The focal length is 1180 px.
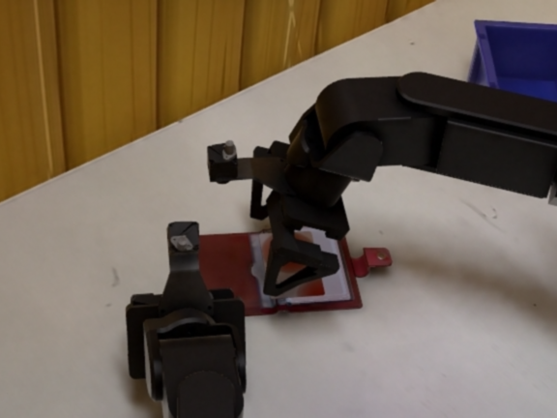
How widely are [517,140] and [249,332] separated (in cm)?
31.0

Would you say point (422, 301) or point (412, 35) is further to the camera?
point (412, 35)

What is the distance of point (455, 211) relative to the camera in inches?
49.01

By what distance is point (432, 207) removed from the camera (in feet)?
4.089

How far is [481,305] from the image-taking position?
3.789 feet

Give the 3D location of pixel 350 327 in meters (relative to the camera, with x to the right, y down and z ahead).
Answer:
(0.069, 0.113, 1.123)

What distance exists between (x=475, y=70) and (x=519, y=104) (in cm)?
36.2

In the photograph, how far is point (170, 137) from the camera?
4.242 ft

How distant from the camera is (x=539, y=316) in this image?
1.150 m

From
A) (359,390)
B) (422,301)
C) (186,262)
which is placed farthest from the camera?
(422,301)

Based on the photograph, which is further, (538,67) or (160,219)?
(538,67)

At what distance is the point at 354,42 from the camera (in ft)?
4.723

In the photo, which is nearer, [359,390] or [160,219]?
[359,390]

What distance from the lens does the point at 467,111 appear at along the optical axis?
3.288ft

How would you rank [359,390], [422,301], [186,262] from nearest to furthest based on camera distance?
[186,262], [359,390], [422,301]

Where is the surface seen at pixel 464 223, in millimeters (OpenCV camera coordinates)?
(195, 15, 1234)

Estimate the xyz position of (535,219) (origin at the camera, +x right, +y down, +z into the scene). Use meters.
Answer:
(0.272, 0.011, 1.245)

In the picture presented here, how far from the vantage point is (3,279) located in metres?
1.134

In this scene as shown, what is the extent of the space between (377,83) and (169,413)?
0.352m

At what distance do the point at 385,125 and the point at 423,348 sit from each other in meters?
0.232

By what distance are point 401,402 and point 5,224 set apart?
433 mm

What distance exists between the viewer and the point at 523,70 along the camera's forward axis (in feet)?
4.575

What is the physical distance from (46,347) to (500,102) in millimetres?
464
